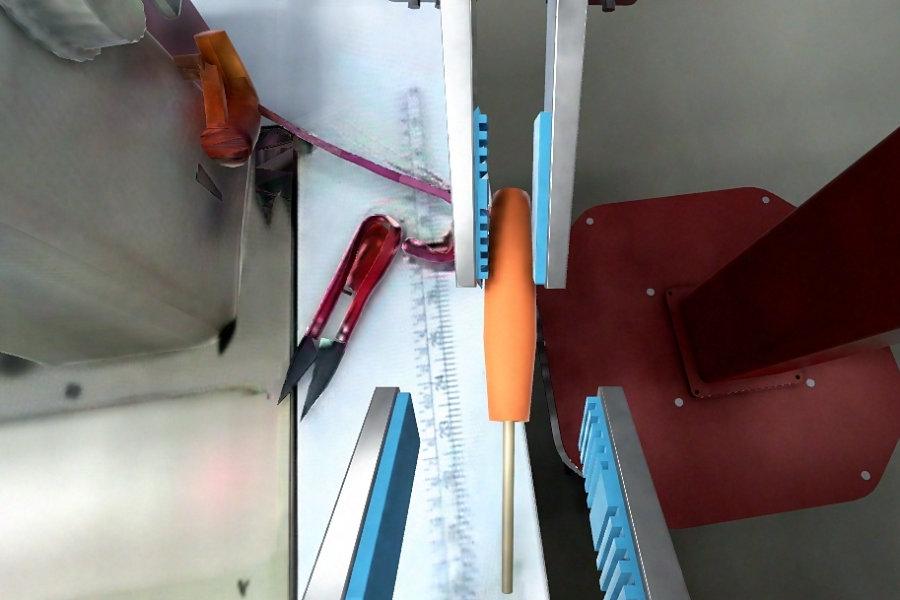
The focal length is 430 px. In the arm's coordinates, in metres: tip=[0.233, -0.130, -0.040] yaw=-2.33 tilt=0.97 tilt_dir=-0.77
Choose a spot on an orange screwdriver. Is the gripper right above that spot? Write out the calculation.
Orange screwdriver: at (508, 293)
Where the gripper would land: (499, 419)
Offset right in the picture ≈ 0.002 m
Offset up in the picture ≈ 0.037 m
Picture right, in the arm's axes = (cos(yaw), sin(yaw)) = (cos(-2.33), sin(-2.33)) = (-0.688, -0.725)
Picture up, in the arm's axes = (-sin(yaw), cos(yaw)) = (0.725, -0.688)
Move = offset right * picture right + offset up * picture up = 0.002 * (-0.688, -0.725) + 0.037 * (0.725, -0.688) = (0.025, -0.027) m
Target = tip + move = (0.233, -0.130) + (0.025, -0.027) = (0.258, -0.157) m
Distance to move = sqrt(0.025^2 + (-0.027)^2) = 0.037 m
Lined up (within 0.02 m)? 0.037 >= 0.02, so no
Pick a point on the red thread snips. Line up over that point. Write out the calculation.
Red thread snips: at (385, 242)
Where the gripper would land: (499, 419)
Offset right in the picture ≈ -0.067 m
Offset up in the picture ≈ 0.109 m
Picture right, in the arm's axes = (cos(yaw), sin(yaw)) = (cos(-2.33), sin(-2.33)) = (-0.688, -0.725)
Picture up, in the arm's axes = (-sin(yaw), cos(yaw)) = (0.725, -0.688)
Move = offset right * picture right + offset up * picture up = -0.067 * (-0.688, -0.725) + 0.109 * (0.725, -0.688) = (0.125, -0.026) m
Target = tip + move = (0.233, -0.130) + (0.125, -0.026) = (0.358, -0.156) m
Distance to move = sqrt(0.125^2 + (-0.026)^2) = 0.128 m
Already lined up (within 0.02 m)? 0.128 >= 0.02, so no
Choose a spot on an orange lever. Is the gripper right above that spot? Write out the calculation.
Orange lever: at (221, 64)
Where the gripper would land: (499, 419)
Offset right in the picture ≈ -0.144 m
Offset up in the picture ≈ 0.183 m
Picture right, in the arm's axes = (cos(yaw), sin(yaw)) = (cos(-2.33), sin(-2.33)) = (-0.688, -0.725)
Picture up, in the arm's axes = (-sin(yaw), cos(yaw)) = (0.725, -0.688)
Move = offset right * picture right + offset up * picture up = -0.144 * (-0.688, -0.725) + 0.183 * (0.725, -0.688) = (0.232, -0.022) m
Target = tip + move = (0.233, -0.130) + (0.232, -0.022) = (0.465, -0.152) m
Distance to move = sqrt(0.232^2 + (-0.022)^2) = 0.233 m
Lined up (within 0.02 m)? 0.233 >= 0.02, so no
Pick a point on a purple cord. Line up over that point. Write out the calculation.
Purple cord: at (291, 126)
Where the gripper would land: (499, 419)
Offset right in the picture ≈ -0.117 m
Offset up in the picture ≈ 0.166 m
Picture right, in the arm's axes = (cos(yaw), sin(yaw)) = (cos(-2.33), sin(-2.33)) = (-0.688, -0.725)
Picture up, in the arm's axes = (-sin(yaw), cos(yaw)) = (0.725, -0.688)
Move = offset right * picture right + offset up * picture up = -0.117 * (-0.688, -0.725) + 0.166 * (0.725, -0.688) = (0.201, -0.029) m
Target = tip + move = (0.233, -0.130) + (0.201, -0.029) = (0.434, -0.159) m
Distance to move = sqrt(0.201^2 + (-0.029)^2) = 0.203 m
Already lined up (within 0.02 m)? 0.203 >= 0.02, so no
